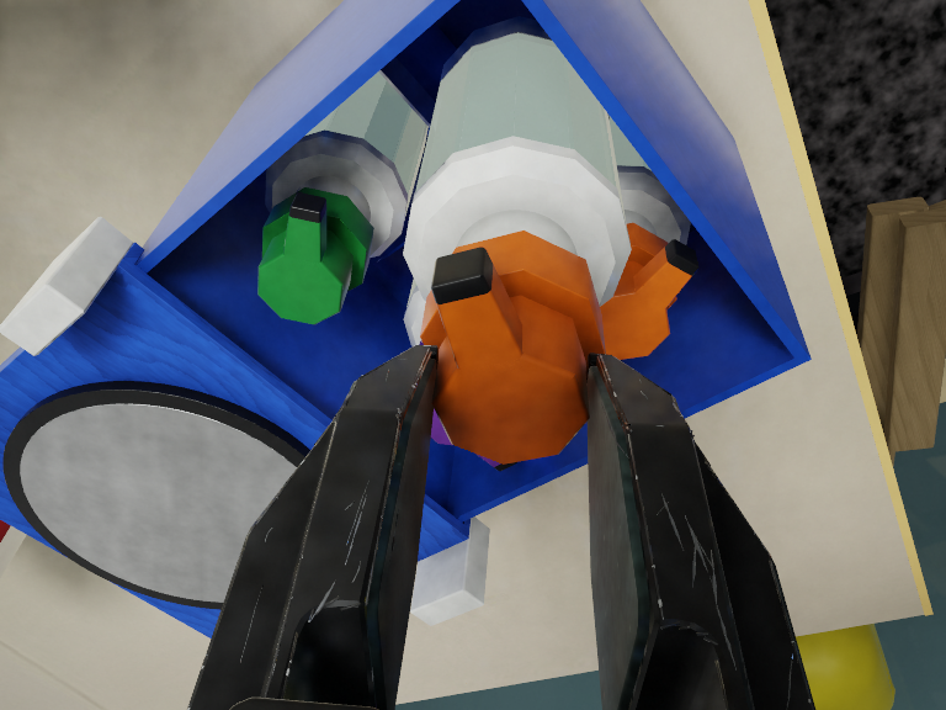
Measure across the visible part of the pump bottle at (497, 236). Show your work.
Physical size ~ 3.9 cm
Edge pixels: (409, 216), (624, 266)
Size in the image = sqrt((624 - 409)**2 + (266 - 216)**2) = 221 px
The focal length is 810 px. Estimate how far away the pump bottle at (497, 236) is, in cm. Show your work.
Depth = focal length * physical size / size in the image = 810 * 3.9 / 221 = 14.3 cm
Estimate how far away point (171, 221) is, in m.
0.202
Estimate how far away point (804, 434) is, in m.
0.378
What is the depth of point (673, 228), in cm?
22.4
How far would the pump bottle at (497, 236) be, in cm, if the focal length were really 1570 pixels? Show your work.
Depth = focal length * physical size / size in the image = 1570 * 3.9 / 221 = 27.7 cm
